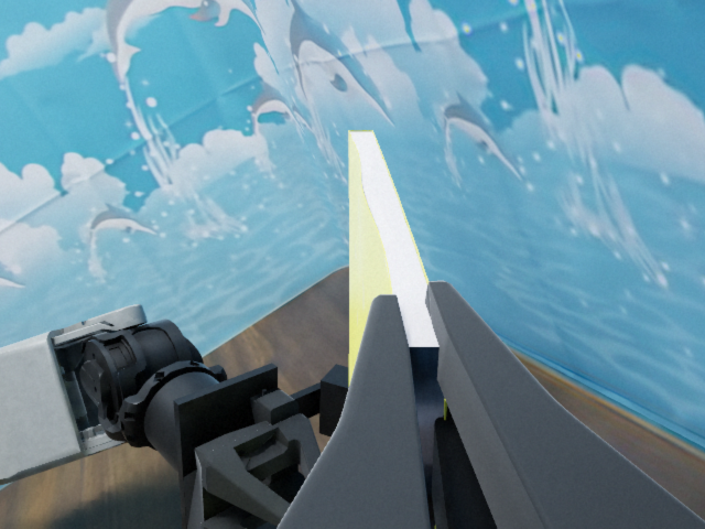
Prompt: What depth would a depth sensor at the camera report for the point at (283, 324), in cm?
Response: ~77.1 centimeters

Prompt: Say the depth of the point at (191, 349). (in cm)
Response: ~47.4 centimeters

Prompt: Which one is more distant from the lens: the point at (283, 464) or the point at (335, 454)?
Response: the point at (283, 464)

Prompt: What depth does the camera see the point at (550, 370) at, in cm?
Response: ~47.5 centimeters

